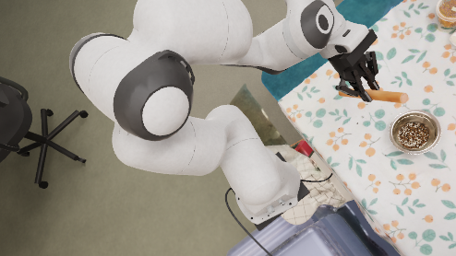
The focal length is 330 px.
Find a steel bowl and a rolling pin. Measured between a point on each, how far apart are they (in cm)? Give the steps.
Steel bowl: pixel (431, 124), depth ~ 92.5 cm
Rolling pin: pixel (390, 96), depth ~ 78.2 cm
Offset in the image plane ~ 18.1 cm
Depth offset = 92.5 - 78.2 = 14.3 cm
Distance = sqrt(offset in the image plane**2 + depth offset**2) = sqrt(18.1**2 + 14.3**2) = 23.1 cm
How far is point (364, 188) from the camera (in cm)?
96.9
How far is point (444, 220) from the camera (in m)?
0.881
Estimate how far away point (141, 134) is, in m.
0.412
